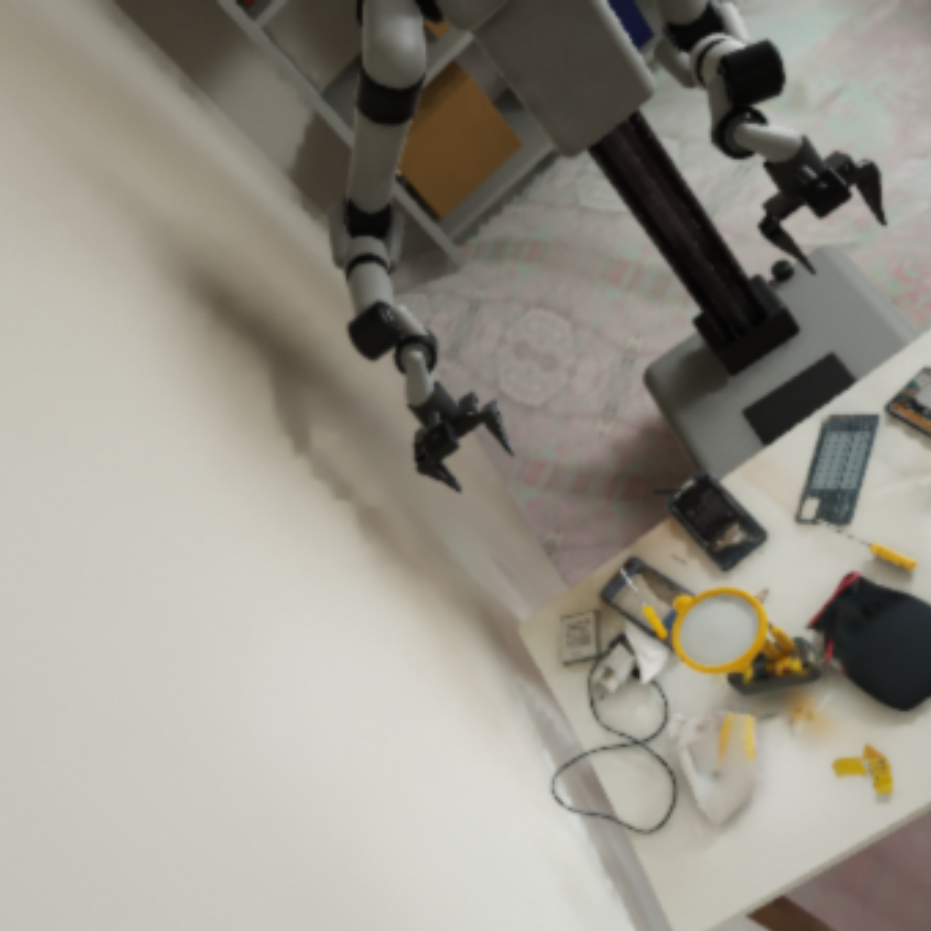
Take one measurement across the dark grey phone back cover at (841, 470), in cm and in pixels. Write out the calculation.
True span: about 7.2 cm
Opposite edges: (810, 461), (865, 477)
Span in the image = sqrt((865 - 810)^2 + (477 - 461)^2) = 57 px
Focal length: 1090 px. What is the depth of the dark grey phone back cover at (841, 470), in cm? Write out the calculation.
Distance from the camera = focal length * true span / span in the image = 1090 * 7.2 / 57 = 137.7 cm
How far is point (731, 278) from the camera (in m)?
2.054
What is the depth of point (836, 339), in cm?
210.0
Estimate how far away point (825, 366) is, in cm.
207.7
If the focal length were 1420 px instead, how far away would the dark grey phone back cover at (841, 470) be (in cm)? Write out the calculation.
Distance from the camera = focal length * true span / span in the image = 1420 * 7.2 / 57 = 179.4 cm
